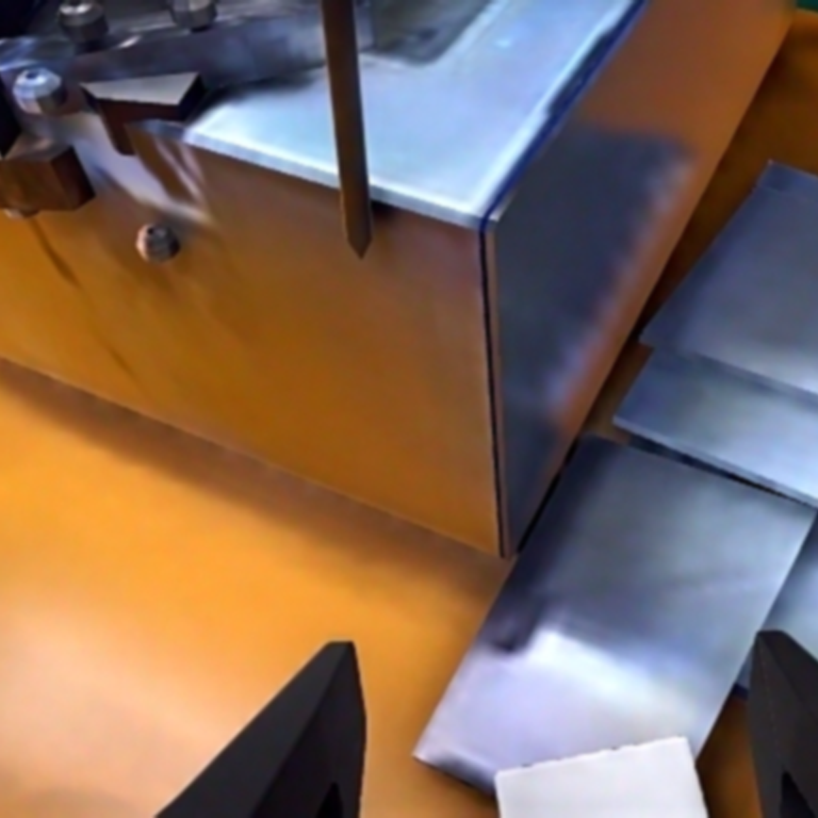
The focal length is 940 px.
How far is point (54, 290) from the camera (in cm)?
15.1
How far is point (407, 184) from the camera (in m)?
0.10
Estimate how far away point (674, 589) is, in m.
0.15
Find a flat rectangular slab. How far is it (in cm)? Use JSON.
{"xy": [559, 674], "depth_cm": 14.2}
